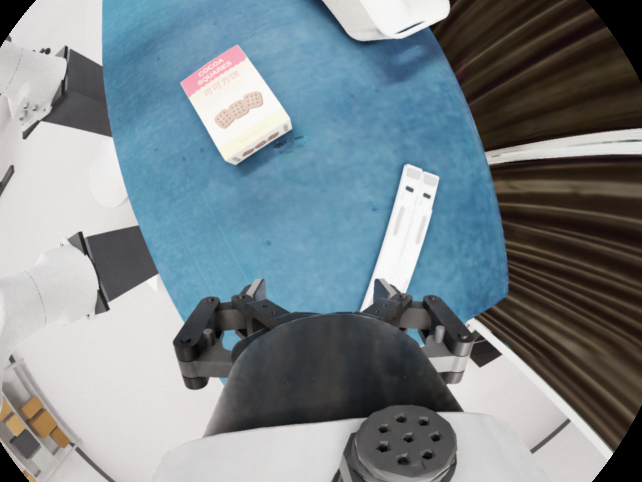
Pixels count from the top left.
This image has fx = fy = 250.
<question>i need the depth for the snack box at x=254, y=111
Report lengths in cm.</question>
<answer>29.1 cm</answer>
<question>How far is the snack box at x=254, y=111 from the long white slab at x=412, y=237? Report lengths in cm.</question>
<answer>28.6 cm</answer>
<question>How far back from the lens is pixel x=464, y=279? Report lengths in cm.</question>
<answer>40.0 cm</answer>
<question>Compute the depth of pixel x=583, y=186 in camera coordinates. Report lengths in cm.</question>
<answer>29.2 cm</answer>
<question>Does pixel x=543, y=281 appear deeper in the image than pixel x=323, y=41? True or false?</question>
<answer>true</answer>
